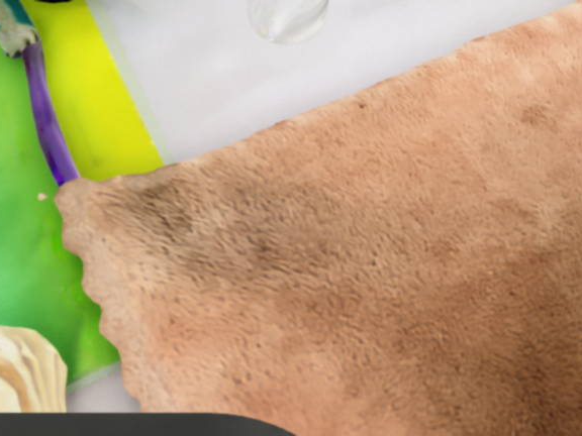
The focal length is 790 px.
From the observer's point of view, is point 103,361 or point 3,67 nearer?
point 103,361

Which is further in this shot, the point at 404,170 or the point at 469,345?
the point at 404,170

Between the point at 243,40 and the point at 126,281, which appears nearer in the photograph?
the point at 126,281

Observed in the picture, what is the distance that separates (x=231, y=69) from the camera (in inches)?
11.28

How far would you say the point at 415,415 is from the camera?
224 millimetres

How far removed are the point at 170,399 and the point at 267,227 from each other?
61 millimetres

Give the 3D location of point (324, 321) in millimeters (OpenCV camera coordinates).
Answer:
(10, 31, 237)

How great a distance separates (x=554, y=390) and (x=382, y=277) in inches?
2.36

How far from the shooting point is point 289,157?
26.1cm

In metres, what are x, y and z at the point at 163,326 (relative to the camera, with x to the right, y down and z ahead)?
(-0.038, 0.032, 0.232)

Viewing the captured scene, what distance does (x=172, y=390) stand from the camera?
22.5 centimetres

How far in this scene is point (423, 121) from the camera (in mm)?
270

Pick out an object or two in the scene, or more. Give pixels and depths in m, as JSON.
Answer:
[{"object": "toothbrush", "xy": [14, 30], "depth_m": 0.272}]

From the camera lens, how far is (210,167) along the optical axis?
0.259 metres

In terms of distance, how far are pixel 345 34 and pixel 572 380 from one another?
0.147 meters

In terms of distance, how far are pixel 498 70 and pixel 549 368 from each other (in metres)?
0.109

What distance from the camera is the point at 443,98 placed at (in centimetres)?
27.4

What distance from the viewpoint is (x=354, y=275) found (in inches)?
9.59
